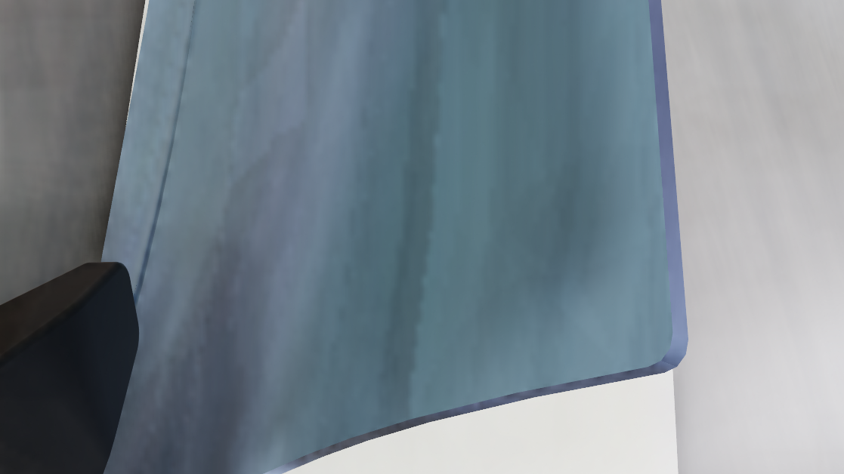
the spot at pixel (x=706, y=448) in-plane TCP correction ... right by 62 mm, down by 118 mm
remaining stroke from fingertips to the spot at pixel (x=715, y=355) ... 136 mm
the spot at pixel (x=715, y=355) left-right relation to gripper ... right
tool tip to the spot at pixel (x=706, y=448) along axis ... 114 mm
